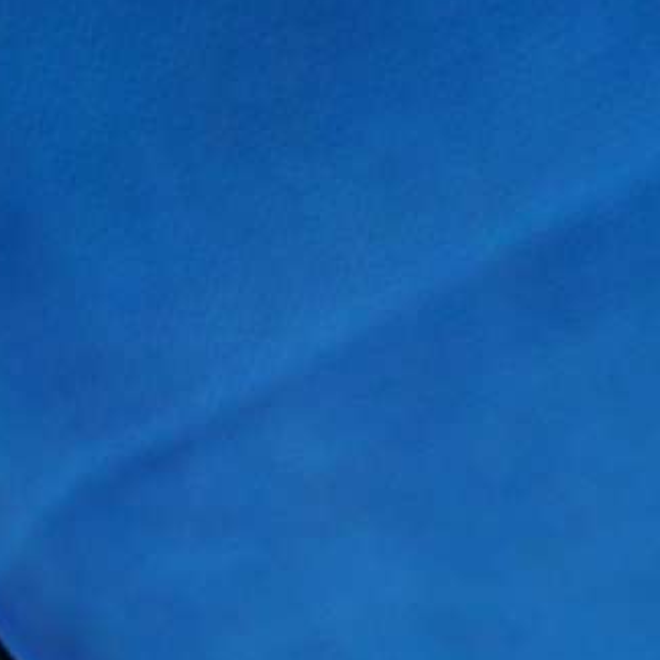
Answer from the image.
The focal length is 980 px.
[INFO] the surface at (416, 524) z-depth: 18.0 centimetres
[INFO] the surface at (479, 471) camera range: 17.8 centimetres
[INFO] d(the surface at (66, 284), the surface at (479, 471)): 7.9 centimetres
